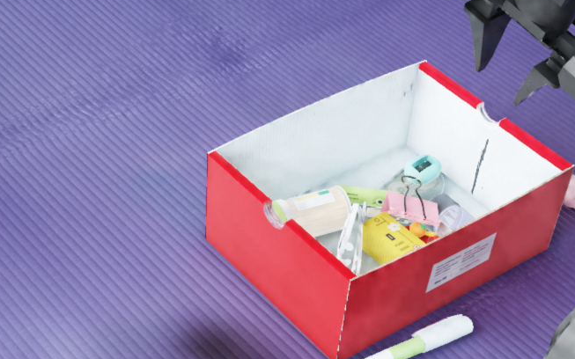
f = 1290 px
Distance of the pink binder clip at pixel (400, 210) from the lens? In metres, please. Approximately 1.21m
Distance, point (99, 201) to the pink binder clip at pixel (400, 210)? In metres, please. Approximately 0.30m
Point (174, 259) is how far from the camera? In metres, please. Approximately 1.22m
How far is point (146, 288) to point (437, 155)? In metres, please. Approximately 0.35m
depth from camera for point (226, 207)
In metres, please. Approximately 1.19m
